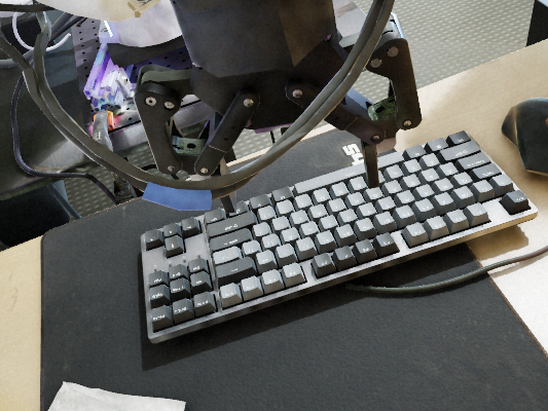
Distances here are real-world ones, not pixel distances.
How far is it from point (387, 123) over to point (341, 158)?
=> 30.1 cm
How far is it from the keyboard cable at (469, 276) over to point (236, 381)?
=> 21.7 cm
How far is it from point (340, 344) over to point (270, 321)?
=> 6.7 cm
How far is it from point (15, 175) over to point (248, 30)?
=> 61.4 cm
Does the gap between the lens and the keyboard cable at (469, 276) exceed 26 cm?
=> yes
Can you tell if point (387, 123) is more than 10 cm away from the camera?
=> yes
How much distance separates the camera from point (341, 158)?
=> 60.4 cm
